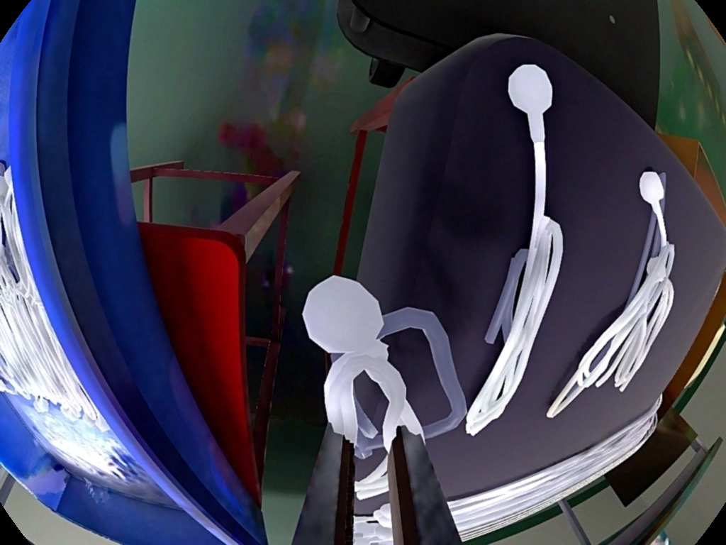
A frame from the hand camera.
What's the distance from my viewpoint to the surface at (563, 395)?
a) 230 mm b) 131 mm
b
What's the depth of the surface at (515, 26) in this frame?
a) 286 mm b) 201 mm c) 406 mm
b
Calculate the distance from the white looped cord located at (341, 316) to the surface at (239, 283).
a) 72 mm b) 43 mm c) 120 mm d) 26 mm
c
Compared with the white looped cord located at (341, 316), is the red stool located at (194, 282) closer to the camera?
a) Yes b) No
b
Roughly how much farther back than the surface at (536, 199) is the surface at (250, 482)?
a) 154 mm b) 100 mm
a
